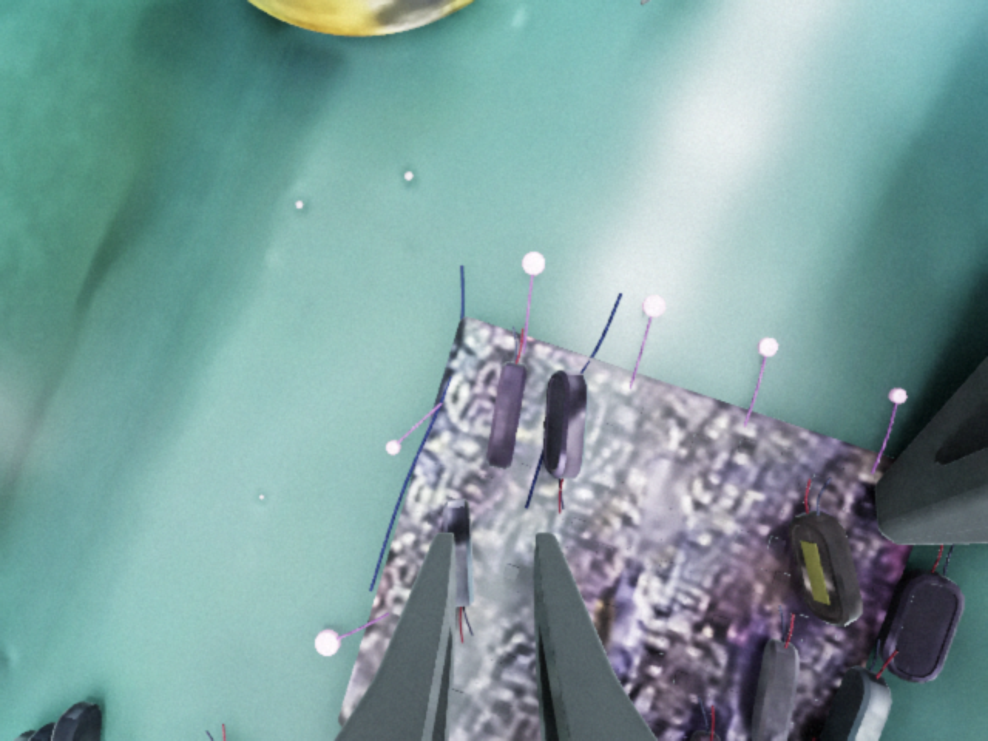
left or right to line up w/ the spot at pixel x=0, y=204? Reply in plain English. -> The side of the gripper that the spot at pixel x=0, y=204 is on is the left.
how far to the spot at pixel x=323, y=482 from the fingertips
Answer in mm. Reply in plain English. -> The distance from the fingertips to the spot at pixel x=323, y=482 is 46 mm.
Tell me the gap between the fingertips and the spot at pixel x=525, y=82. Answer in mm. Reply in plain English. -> Measured from the fingertips, the spot at pixel x=525, y=82 is 94 mm away.
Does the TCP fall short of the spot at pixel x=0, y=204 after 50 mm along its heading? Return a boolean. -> true
